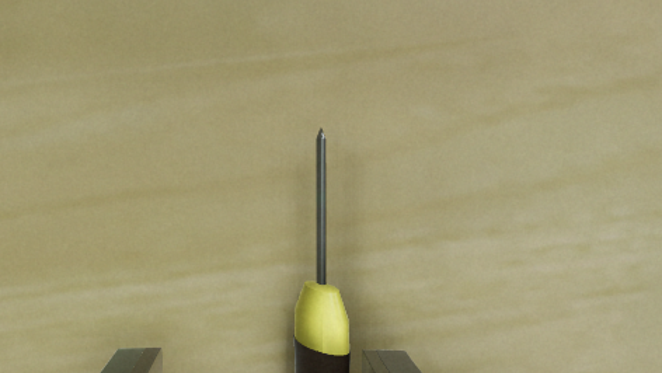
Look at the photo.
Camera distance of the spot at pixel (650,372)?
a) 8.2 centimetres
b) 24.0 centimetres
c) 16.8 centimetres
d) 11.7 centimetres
c) 16.8 centimetres
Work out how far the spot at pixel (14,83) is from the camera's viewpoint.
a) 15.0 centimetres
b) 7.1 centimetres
a) 15.0 centimetres
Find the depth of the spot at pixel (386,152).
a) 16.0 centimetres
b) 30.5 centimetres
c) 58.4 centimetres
a) 16.0 centimetres
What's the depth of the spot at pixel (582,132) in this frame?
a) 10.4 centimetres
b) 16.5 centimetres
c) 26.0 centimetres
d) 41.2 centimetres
b) 16.5 centimetres
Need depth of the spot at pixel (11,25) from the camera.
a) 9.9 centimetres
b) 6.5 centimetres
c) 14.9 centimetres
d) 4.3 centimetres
c) 14.9 centimetres
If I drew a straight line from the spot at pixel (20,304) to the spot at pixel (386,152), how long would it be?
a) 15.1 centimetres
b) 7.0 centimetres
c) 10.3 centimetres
b) 7.0 centimetres
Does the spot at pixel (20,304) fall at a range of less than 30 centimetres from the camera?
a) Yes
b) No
a) Yes
